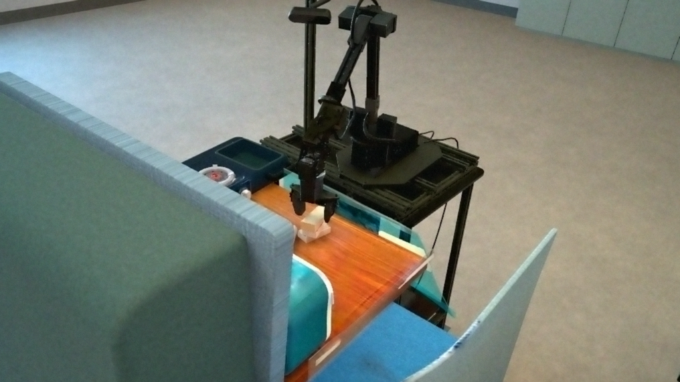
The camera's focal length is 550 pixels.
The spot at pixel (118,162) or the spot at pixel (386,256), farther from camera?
the spot at pixel (386,256)

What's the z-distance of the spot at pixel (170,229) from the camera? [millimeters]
590 mm

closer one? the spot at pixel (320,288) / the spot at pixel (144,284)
the spot at pixel (144,284)

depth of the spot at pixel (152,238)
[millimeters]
576 mm

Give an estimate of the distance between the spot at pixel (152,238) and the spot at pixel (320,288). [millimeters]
265 mm

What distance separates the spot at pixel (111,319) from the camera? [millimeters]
505 mm

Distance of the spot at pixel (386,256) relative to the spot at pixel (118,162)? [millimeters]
531 mm

